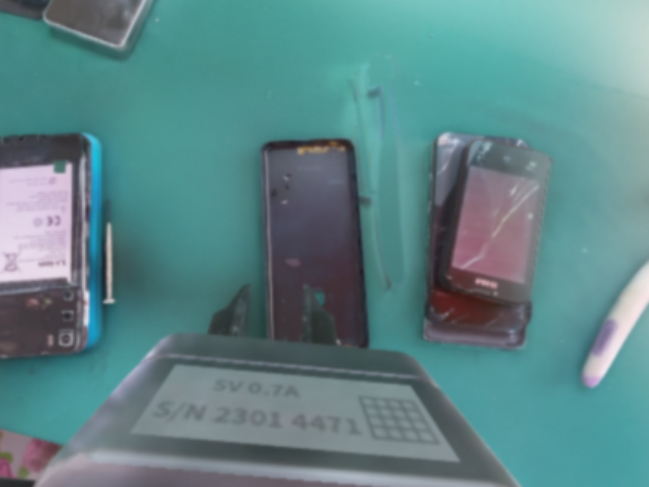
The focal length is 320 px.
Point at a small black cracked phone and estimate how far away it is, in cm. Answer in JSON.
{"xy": [492, 251], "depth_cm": 22.9}
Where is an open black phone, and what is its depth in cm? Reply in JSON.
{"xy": [48, 223], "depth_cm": 23.7}
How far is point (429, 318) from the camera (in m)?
0.236
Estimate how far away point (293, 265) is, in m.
0.253
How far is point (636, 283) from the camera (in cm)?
24.2
